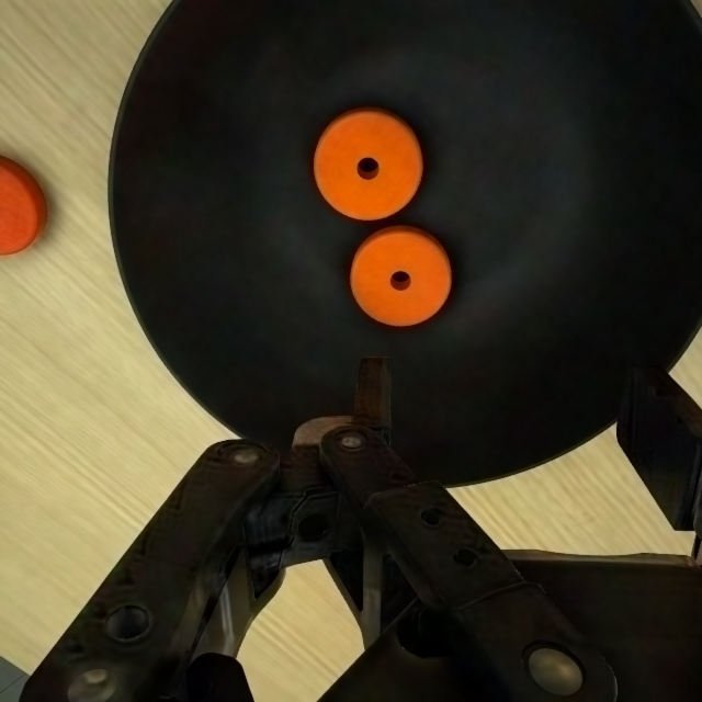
In terms of distance from the camera, by what margin does the spot at pixel (54, 265) exceed the spot at pixel (426, 643)? Use inches. Digits only.
7.2
Say how much deeper the spot at pixel (282, 646) sits than the spot at pixel (369, 174). Use inches. Digits only.
5.4
distance from the spot at pixel (426, 643) to the spot at pixel (369, 174)? Use inches. Digits only.
7.0
Tell me if the spot at pixel (427, 370) is farther away than the spot at pixel (351, 37). Reply YES or NO.
YES.
Need depth of the spot at pixel (417, 117) from the camera. Use inches. Digits only.
9.1
